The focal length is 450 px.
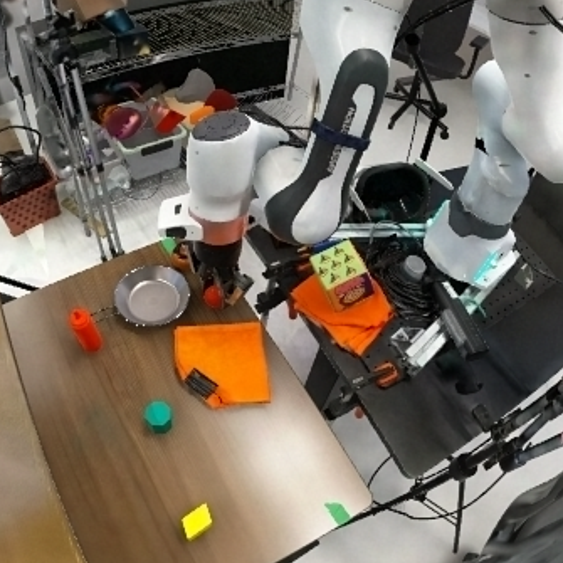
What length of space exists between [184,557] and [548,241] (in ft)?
3.74

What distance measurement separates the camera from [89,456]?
590 millimetres

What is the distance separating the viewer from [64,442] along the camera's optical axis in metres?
0.60

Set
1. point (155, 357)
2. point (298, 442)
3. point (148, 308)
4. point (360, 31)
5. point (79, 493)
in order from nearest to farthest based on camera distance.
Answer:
point (360, 31)
point (79, 493)
point (298, 442)
point (155, 357)
point (148, 308)

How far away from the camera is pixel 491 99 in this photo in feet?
2.05

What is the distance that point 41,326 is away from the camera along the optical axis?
2.357 feet

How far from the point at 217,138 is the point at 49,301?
18.92 inches

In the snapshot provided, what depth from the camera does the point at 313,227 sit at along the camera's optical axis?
52.4cm

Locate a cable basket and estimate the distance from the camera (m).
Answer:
(15,189), 1.599 m

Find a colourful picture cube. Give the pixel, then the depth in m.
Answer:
(335, 276), 0.732 m

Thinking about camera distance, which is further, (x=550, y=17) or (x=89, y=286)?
(x=89, y=286)

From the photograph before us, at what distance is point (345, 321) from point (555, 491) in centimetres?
52.9

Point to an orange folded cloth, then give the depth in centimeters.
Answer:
(227, 378), 68.6 centimeters

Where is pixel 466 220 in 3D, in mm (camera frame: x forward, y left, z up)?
(746, -327, 114)

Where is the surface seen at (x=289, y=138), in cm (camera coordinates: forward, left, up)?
(56.7, -1.4, 18.7)

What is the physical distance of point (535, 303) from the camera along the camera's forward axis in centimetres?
91.8

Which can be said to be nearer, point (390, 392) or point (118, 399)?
point (118, 399)

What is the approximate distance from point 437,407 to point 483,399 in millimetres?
102

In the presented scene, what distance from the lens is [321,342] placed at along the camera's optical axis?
30.35 inches

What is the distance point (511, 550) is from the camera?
655mm

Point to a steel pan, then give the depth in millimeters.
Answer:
(167,289), 801 millimeters
